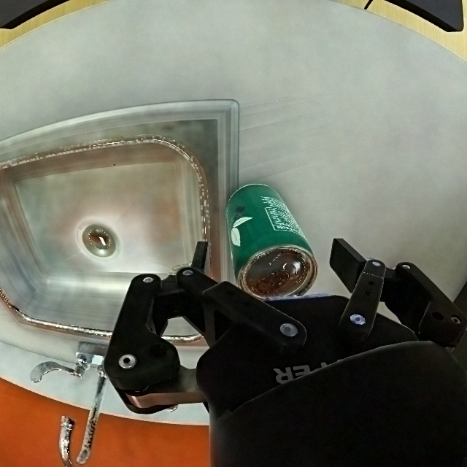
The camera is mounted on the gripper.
I need the distance from the fingertips to point (295, 58). Tell me briefly. Answer: Point (295, 58) lies roughly 16.1 cm from the fingertips.
Point the gripper at point (198, 125): going by the camera picture, up or down? Use a full sentence. Answer: To line up on point (198, 125), the camera view shows the gripper should go up.
Whether point (209, 218) is to the gripper's right. True or false? Answer: False.
Point (198, 125), left or right of the fingertips, and how much? Use a full sentence. Answer: Centering the tool tip on point (198, 125) calls for a sideways translation of 5.3 cm left.
